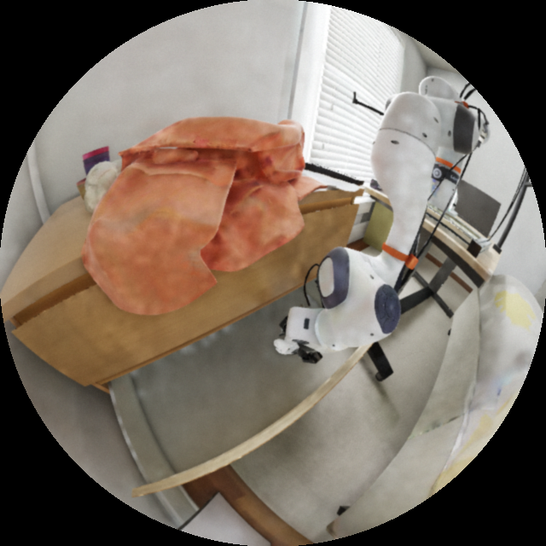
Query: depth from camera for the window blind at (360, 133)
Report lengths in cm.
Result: 85.5 cm
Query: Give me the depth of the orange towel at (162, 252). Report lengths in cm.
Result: 14.7 cm
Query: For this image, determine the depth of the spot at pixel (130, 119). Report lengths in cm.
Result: 32.5 cm
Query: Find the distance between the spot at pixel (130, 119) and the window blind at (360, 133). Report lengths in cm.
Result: 118.3 cm
